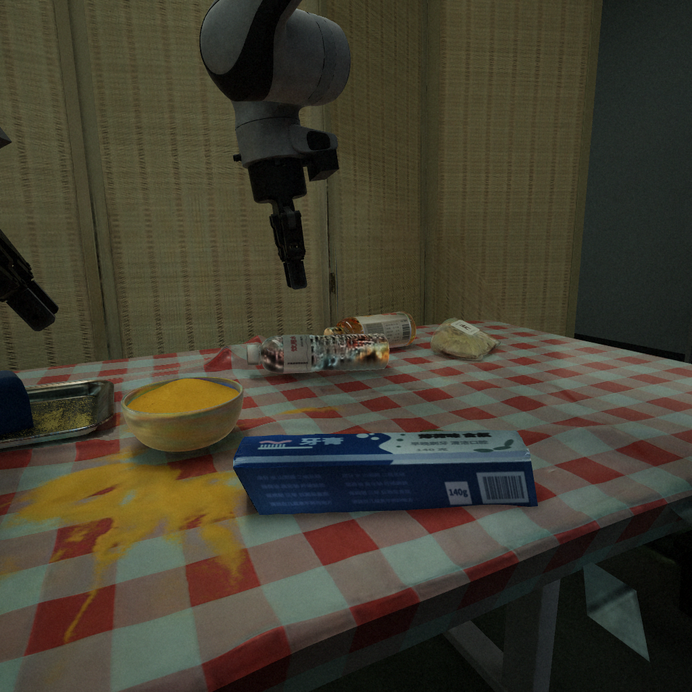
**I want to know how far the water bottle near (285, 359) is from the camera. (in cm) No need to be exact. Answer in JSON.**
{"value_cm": 68}

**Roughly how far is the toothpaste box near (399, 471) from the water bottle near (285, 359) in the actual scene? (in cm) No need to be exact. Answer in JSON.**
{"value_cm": 36}

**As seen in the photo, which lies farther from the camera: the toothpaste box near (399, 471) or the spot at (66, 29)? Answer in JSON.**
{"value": "spot at (66, 29)"}

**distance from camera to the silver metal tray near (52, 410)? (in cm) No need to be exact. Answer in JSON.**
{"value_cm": 58}

